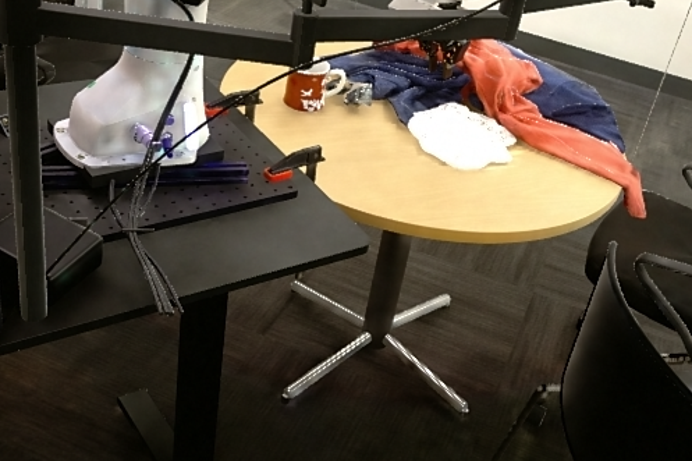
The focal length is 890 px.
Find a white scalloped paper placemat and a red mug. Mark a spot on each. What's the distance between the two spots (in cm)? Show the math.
White scalloped paper placemat: at (450, 119), depth ~ 192.2 cm
Red mug: at (312, 85), depth ~ 186.8 cm
Gap in the image plane ~ 30.3 cm
Depth gap = 192.2 - 186.8 = 5.4 cm
Total distance = sqrt(gap in the image plane**2 + depth gap**2) = sqrt(30.3**2 + 5.4**2) = 30.8 cm
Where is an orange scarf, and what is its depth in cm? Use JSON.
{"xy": [507, 78], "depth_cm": 201.8}
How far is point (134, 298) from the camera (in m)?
1.089
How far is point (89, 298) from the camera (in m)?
1.077
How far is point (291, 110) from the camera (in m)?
1.893
